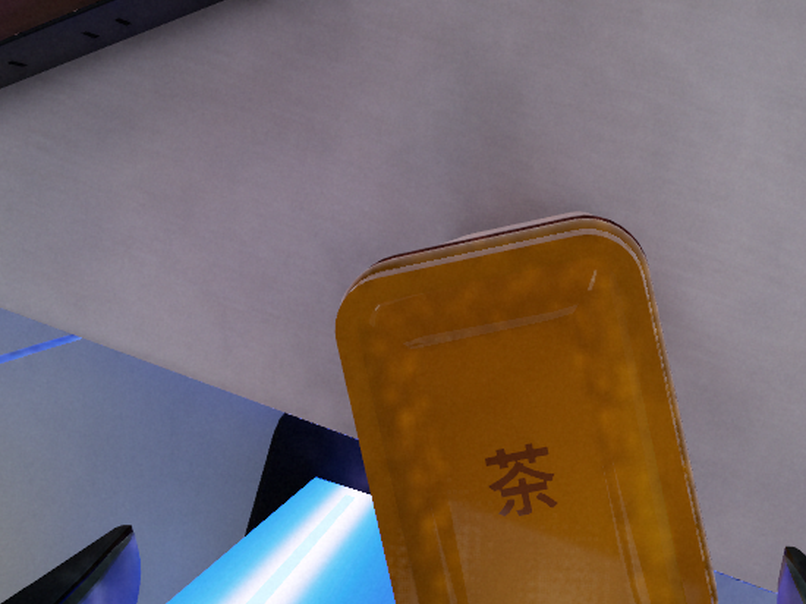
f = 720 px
In the photo, pixel [783, 188] is found to the right of the gripper.
The left/right displacement of pixel [293, 295] relative to the tool tip is 7.7 centimetres left.
From the hand's current position, pixel [22, 254] is to the left.
The axial distance from the jaws to pixel [783, 188] is 16.7 centimetres.
The gripper's remaining advance to be level with pixel [22, 254] is 17.1 centimetres.
Measured from the camera, pixel [293, 295] is 26.6 centimetres away.
